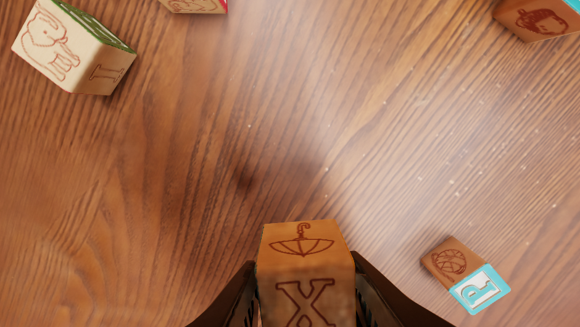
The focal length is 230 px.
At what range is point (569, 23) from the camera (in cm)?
11.5

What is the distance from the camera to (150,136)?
14.1 cm

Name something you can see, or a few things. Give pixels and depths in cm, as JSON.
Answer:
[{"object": "alphabet block", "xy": [78, 67], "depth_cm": 10.2}]

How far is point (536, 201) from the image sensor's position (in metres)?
0.167

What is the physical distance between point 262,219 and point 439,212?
12.7 centimetres

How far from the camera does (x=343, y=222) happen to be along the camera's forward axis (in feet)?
0.537

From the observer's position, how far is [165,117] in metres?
0.139

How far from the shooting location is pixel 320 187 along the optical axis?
0.156 metres

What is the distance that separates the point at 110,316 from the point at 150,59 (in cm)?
20.0

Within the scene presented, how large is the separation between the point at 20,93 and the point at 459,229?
30.4 cm

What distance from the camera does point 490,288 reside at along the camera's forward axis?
147 mm

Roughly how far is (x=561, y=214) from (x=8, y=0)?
376 millimetres

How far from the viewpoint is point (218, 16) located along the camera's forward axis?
0.415ft

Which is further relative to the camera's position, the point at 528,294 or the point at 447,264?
the point at 528,294

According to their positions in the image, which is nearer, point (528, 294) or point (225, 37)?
point (225, 37)

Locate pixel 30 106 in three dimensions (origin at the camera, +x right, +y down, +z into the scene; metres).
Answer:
(-0.159, -0.035, 0.132)

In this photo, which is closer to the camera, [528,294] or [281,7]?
[281,7]

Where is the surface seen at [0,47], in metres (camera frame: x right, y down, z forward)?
(-0.166, -0.066, 0.124)
